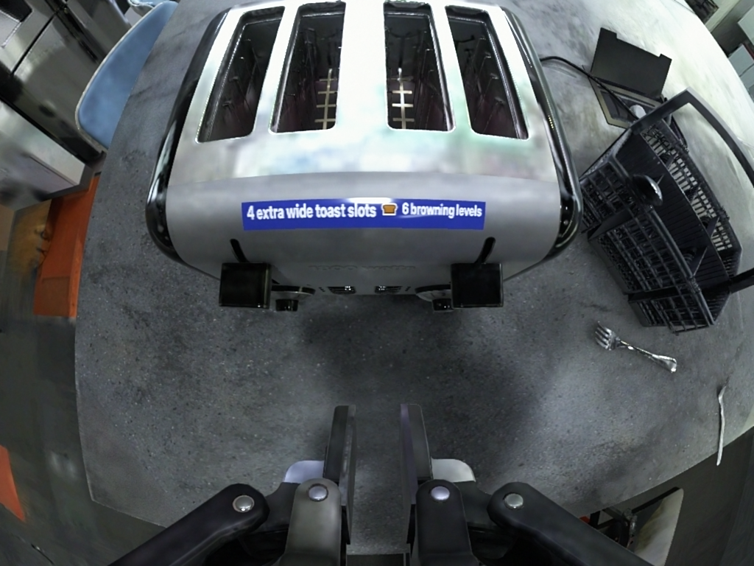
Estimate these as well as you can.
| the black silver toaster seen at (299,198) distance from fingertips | 11.2 centimetres |
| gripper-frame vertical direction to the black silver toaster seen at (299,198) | up |
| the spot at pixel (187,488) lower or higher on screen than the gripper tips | lower |
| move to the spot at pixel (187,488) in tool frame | left by 22.3 centimetres / down by 22.8 centimetres / forward by 11.7 centimetres |
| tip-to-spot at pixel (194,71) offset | left by 13.0 centimetres / up by 17.9 centimetres / forward by 11.2 centimetres |
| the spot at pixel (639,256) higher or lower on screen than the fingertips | higher |
